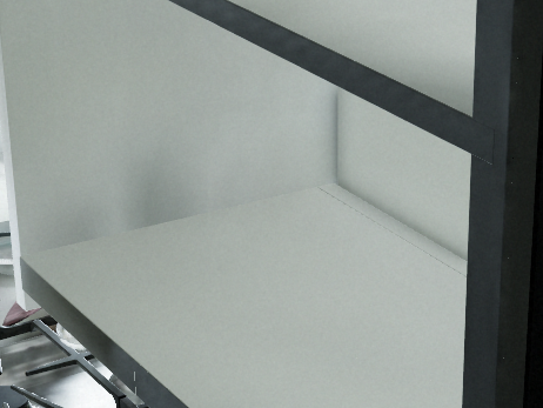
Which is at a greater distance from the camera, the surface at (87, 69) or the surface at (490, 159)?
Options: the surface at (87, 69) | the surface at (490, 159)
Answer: the surface at (87, 69)
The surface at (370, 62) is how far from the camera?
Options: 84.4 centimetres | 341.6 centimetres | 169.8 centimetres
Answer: 84.4 centimetres
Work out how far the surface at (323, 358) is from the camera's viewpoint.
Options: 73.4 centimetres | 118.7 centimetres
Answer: 118.7 centimetres
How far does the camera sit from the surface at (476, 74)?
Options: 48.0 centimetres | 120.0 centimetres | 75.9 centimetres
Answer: 75.9 centimetres
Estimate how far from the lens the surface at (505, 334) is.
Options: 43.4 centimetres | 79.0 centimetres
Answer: 79.0 centimetres
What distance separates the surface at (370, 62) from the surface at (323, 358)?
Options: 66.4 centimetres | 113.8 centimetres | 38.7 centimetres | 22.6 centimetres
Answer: 38.7 centimetres
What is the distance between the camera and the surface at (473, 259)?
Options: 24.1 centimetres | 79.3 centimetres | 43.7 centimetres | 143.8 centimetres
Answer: 79.3 centimetres
